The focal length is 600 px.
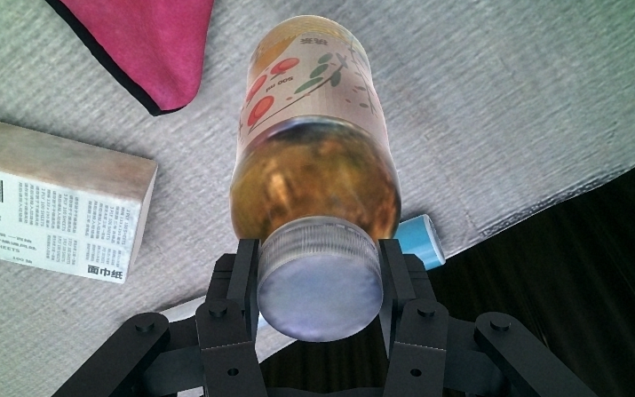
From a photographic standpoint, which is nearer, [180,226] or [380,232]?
[380,232]

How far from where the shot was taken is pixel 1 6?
0.397 metres

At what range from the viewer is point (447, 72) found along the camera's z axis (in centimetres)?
42.8

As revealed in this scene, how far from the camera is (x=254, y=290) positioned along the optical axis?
0.181 metres

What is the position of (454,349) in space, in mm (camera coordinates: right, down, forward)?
(35, 39, 157)

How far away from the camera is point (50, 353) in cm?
59.2

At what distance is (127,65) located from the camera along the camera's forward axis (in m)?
0.389

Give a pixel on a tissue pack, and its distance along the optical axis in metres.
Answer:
(84, 186), 0.415 metres

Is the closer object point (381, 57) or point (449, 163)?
point (381, 57)

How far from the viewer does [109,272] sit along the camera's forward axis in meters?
0.458

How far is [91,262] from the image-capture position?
0.452 m

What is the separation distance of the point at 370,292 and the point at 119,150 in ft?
1.086

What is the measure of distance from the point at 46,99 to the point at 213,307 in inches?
13.37

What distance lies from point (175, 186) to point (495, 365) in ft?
1.203

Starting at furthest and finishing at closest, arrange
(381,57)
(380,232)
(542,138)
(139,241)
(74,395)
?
1. (139,241)
2. (542,138)
3. (381,57)
4. (380,232)
5. (74,395)

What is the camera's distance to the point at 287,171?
0.655ft

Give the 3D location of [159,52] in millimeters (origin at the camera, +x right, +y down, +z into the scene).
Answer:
(-102, -94, 389)

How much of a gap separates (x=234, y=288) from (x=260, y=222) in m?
0.036
